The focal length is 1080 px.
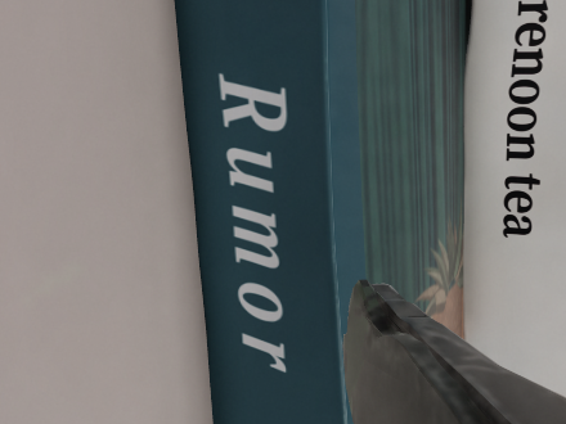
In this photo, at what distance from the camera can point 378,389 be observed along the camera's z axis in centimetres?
13.2

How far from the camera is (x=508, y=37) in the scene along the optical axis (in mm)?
333

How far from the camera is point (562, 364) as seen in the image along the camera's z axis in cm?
35.2

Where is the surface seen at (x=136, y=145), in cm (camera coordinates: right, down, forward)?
(-3.4, -1.6, 25.1)

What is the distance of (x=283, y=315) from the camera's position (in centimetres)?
27.3

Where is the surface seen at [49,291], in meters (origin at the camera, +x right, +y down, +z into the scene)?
(-0.050, 0.017, 0.229)

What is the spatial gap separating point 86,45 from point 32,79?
0.061 feet

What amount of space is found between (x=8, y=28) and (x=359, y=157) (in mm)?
98

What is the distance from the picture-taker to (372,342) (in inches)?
5.28

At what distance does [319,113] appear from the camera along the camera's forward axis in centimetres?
25.4

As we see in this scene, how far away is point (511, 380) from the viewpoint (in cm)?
10.7

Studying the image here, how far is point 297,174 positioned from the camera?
261 mm

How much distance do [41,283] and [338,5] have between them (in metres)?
0.094

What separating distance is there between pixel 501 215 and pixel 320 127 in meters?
0.113

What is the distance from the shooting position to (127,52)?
9.64 inches

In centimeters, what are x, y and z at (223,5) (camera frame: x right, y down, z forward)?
(-1.4, -4.9, 25.4)
